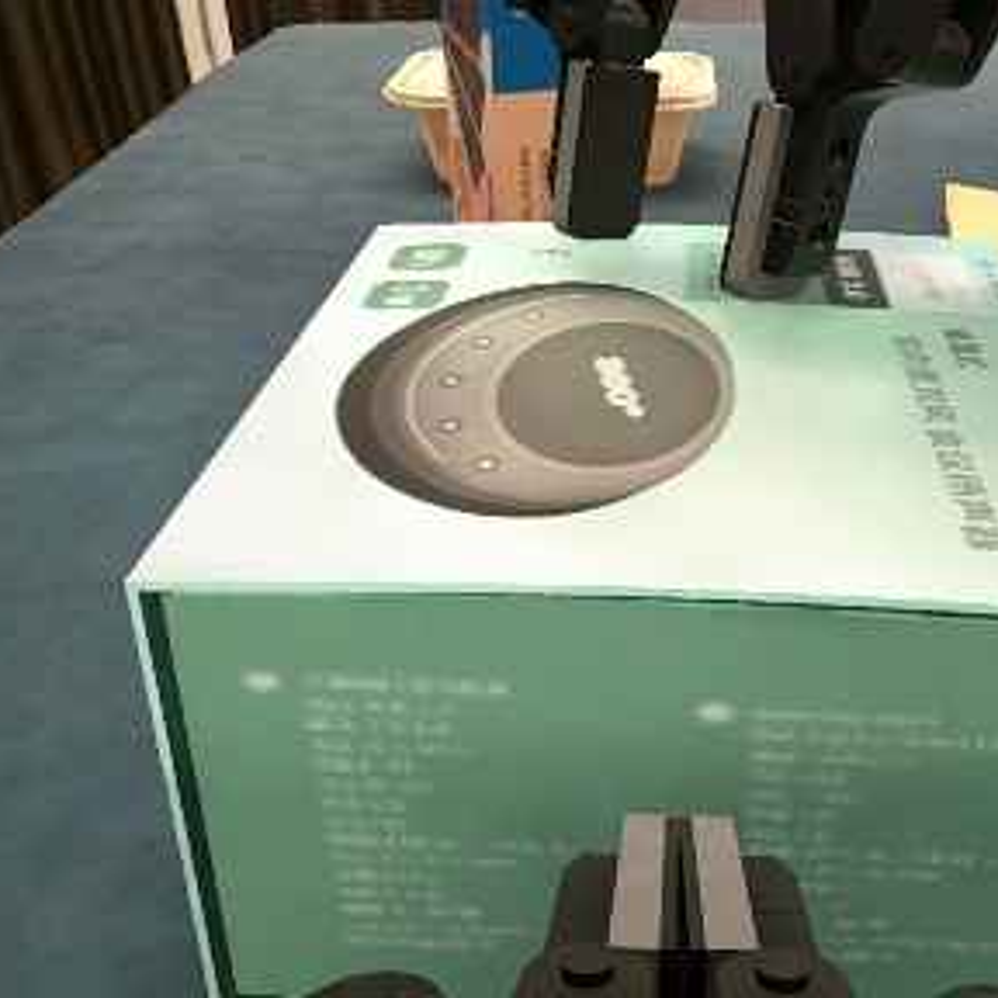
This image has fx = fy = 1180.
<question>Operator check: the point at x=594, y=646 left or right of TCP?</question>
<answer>left</answer>
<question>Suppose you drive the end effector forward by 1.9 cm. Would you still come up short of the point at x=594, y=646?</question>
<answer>yep</answer>
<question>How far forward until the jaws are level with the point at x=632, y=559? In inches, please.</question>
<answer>about 1.3 in</answer>
